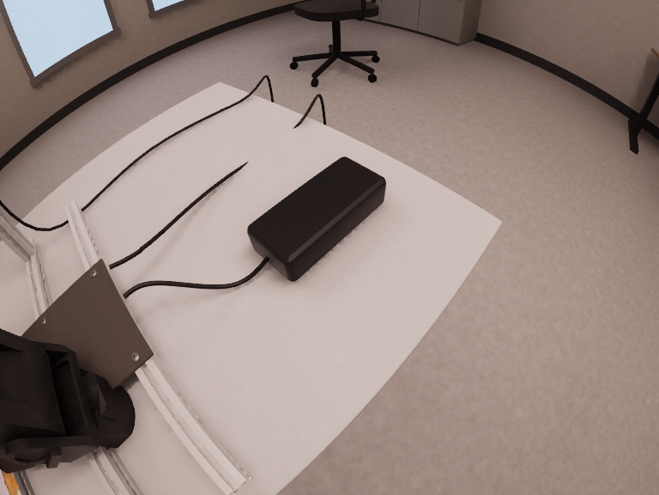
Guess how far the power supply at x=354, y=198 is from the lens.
Approximately 27.8 cm
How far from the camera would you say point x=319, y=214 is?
Approximately 26.8 cm
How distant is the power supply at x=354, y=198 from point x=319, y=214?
Approximately 3.6 cm
